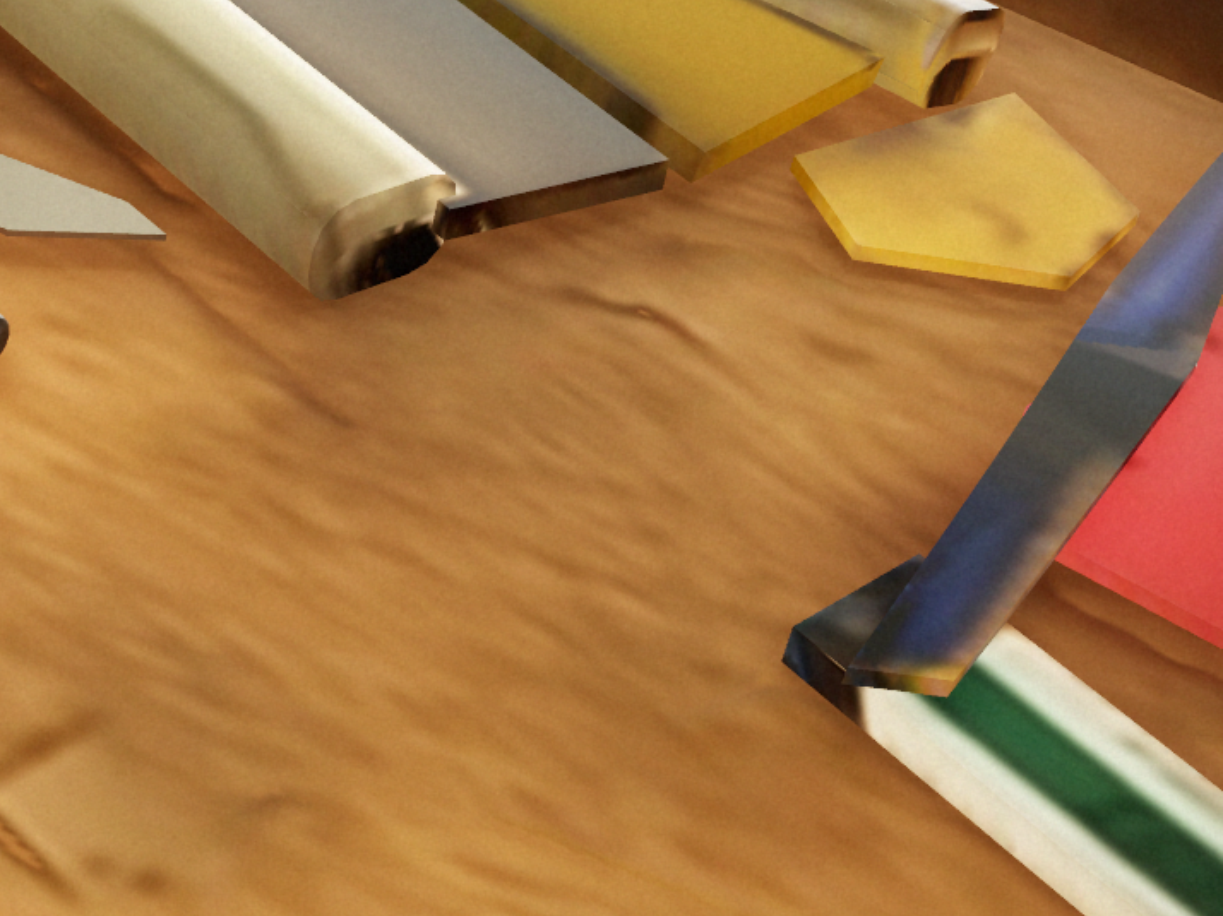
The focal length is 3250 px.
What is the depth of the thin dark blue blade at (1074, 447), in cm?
34.8
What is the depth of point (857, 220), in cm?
36.7
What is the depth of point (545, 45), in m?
0.38
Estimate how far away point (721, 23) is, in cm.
38.8
